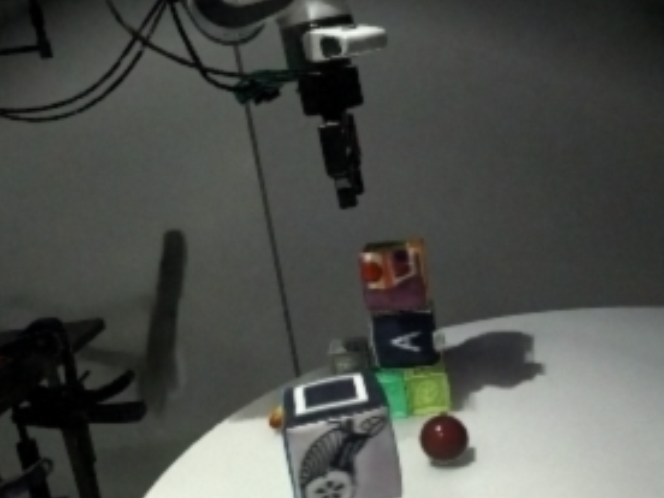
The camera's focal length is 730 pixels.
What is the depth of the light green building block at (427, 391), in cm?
92.0
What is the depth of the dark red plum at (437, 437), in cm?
80.4
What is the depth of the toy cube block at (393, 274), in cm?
93.9
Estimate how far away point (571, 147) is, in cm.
171.2
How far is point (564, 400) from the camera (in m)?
0.920
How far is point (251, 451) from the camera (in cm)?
91.4
